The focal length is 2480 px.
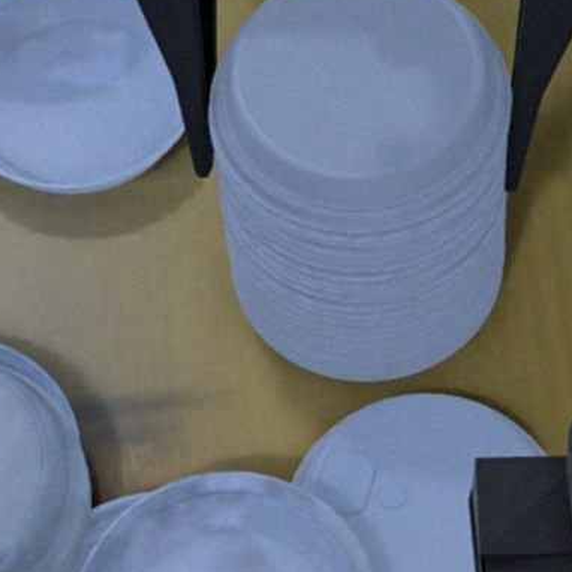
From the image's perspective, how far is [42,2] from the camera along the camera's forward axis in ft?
2.676

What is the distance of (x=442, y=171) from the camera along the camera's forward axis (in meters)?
0.668

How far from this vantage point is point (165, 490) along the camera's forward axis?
2.308 ft

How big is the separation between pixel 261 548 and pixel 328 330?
2.65 inches

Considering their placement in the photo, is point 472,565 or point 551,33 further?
point 472,565

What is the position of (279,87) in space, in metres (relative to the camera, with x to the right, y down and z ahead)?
(-0.002, -0.054, 0.676)

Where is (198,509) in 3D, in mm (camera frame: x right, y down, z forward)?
(-25, 64, 710)

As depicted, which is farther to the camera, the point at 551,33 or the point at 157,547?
the point at 157,547

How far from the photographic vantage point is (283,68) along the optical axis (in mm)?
679

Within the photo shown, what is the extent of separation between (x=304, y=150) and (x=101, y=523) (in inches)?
5.28

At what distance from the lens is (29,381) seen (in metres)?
0.721

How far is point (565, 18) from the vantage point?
661 millimetres

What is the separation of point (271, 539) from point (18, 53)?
201 mm

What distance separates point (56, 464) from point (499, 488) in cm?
27.7

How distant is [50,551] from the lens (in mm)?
695

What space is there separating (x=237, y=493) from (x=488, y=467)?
10.61 inches

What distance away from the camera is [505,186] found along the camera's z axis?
27.45 inches

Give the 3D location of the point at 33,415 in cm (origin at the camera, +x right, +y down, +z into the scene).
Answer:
(-7.1, 3.6, 70.2)

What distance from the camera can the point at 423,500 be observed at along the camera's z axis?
2.354ft

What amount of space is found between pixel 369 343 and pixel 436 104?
0.304ft
